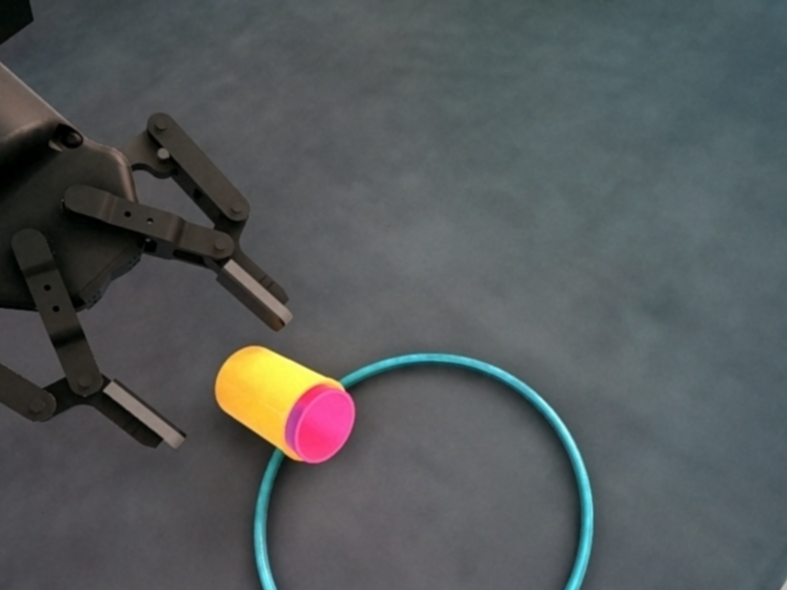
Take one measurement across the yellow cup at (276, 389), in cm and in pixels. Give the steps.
Real span ~ 3.4 cm
Opposite edges: (253, 430), (293, 361)
Span in pixels = sqrt((293 - 253)**2 + (430 - 361)**2) = 80 px
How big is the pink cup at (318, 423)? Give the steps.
Real span ~ 3.2 cm
Opposite edges: (301, 458), (336, 388)
Span in pixels = sqrt((336 - 301)**2 + (458 - 388)**2) = 78 px
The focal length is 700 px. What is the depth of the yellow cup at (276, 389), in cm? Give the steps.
Depth = focal length * real span / span in pixels = 700 * 3.4 / 80 = 29.8 cm
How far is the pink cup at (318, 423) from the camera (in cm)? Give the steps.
Depth = focal length * real span / span in pixels = 700 * 3.2 / 78 = 28.7 cm
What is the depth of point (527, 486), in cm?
30.1
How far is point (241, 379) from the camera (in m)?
0.307
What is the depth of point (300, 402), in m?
0.289
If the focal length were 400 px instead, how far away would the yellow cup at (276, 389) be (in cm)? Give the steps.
Depth = focal length * real span / span in pixels = 400 * 3.4 / 80 = 17.0 cm
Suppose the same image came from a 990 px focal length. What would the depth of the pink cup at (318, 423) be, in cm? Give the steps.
Depth = focal length * real span / span in pixels = 990 * 3.2 / 78 = 40.6 cm
